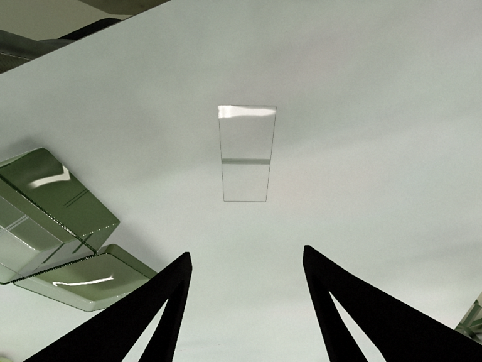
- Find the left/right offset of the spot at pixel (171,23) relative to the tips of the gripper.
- Left: 6 centimetres.
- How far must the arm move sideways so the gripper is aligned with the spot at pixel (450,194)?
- Right: 24 centimetres.
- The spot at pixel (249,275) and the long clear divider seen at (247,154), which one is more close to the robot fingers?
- The long clear divider seen at (247,154).
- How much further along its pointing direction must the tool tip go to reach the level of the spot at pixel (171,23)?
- About 8 centimetres.
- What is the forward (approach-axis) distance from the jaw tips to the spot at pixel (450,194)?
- About 11 centimetres.
